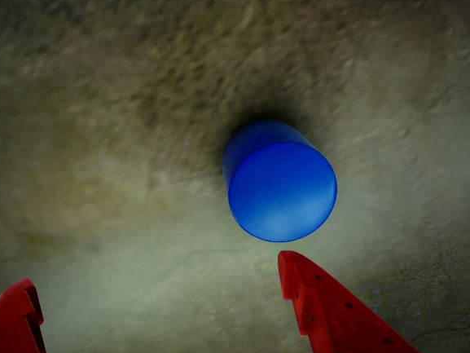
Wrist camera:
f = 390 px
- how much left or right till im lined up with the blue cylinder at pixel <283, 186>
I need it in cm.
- right by 2.4 cm
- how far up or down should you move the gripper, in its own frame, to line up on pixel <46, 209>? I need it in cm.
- down by 2.0 cm
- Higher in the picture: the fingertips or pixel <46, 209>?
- pixel <46, 209>
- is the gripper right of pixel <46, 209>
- yes
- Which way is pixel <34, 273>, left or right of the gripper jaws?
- left
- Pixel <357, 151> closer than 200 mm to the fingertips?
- yes
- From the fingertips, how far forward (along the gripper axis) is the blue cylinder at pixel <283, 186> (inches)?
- 1.1 in
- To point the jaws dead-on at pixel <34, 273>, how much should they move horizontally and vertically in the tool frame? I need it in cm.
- left by 7.9 cm / down by 5.1 cm
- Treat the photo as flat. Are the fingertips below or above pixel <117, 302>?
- above
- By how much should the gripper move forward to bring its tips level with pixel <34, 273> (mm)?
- 58 mm
